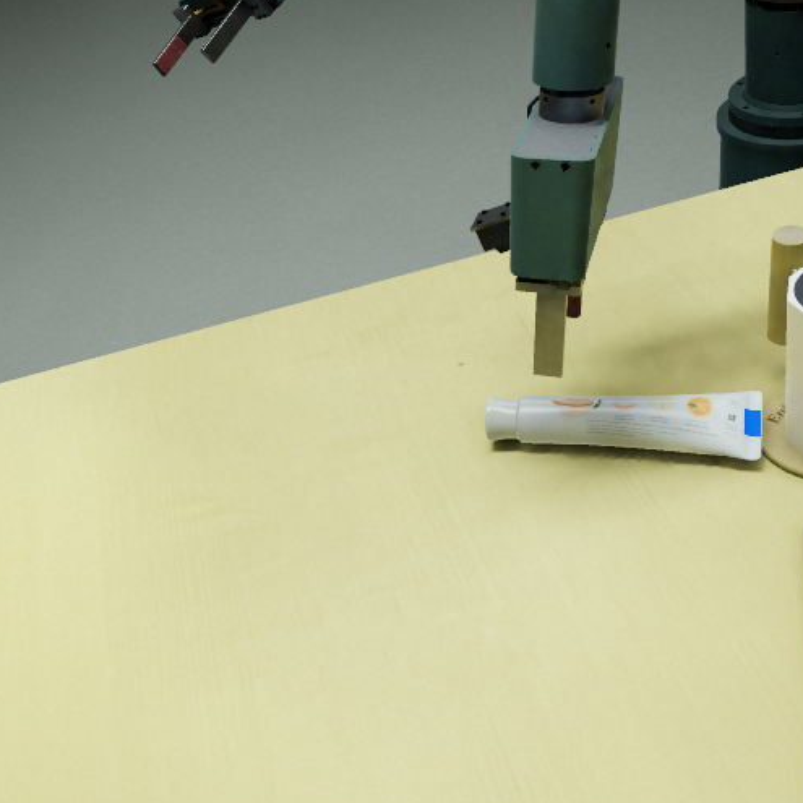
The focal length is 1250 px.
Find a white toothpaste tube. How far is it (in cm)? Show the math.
Pixel: (674, 429)
Opposite edges: (516, 425), (762, 425)
Apparent size = 762 - 516 = 246 px
Actual size ≈ 15.3 cm
Depth = focal length × actual size / apparent size = 1250 × 15.3 / 246 = 77.7 cm
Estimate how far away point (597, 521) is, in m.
0.781
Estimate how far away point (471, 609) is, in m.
0.746
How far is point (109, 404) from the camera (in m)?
1.015
